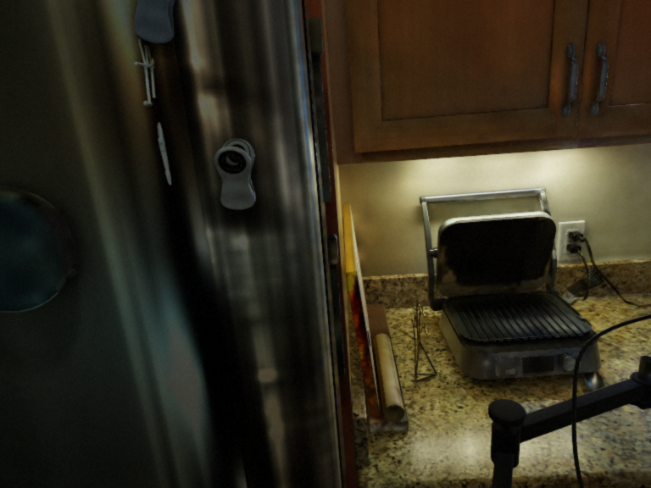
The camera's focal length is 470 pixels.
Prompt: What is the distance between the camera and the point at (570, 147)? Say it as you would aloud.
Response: thirty-seven inches

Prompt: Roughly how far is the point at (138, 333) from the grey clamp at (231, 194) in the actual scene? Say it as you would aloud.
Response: eight inches

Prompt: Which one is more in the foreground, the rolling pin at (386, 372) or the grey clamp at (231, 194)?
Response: the grey clamp

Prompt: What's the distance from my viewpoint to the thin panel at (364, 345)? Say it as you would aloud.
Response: thirty-three inches

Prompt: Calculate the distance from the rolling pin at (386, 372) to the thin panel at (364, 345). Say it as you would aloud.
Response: six inches

